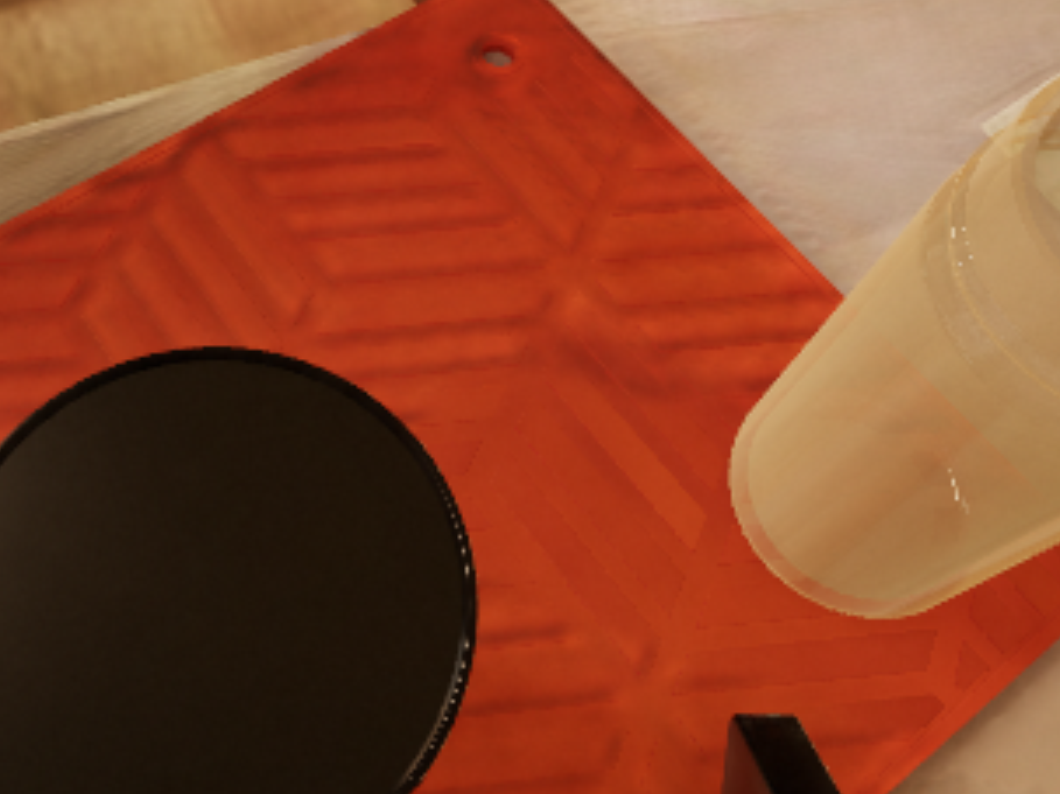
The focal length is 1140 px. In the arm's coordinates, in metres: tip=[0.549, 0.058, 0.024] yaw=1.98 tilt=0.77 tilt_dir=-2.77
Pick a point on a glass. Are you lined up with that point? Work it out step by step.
Glass: at (1040, 295)
Spot straight below the gripper: (357, 784)
Gap right in the image ≈ 0.074 m
Gap up in the image ≈ 0.042 m
Image right, in the arm's axes = (cos(yaw), sin(yaw)) = (cos(1.98), sin(1.98)) = (-0.398, 0.917)
Image up, in the arm's axes = (-sin(yaw), cos(yaw)) = (-0.917, -0.398)
Move = gap right × image right + gap up × image up = 0.074 × (-0.398, 0.917) + 0.042 × (-0.917, -0.398) = (-0.068, 0.051) m
New position = tip + move = (0.549, 0.058) + (-0.068, 0.051) = (0.481, 0.109) m
Length of the move = √((-0.068)² + 0.051²) = 0.085 m
Lined up (within 0.02 m)? 0.085 ≥ 0.02, so no
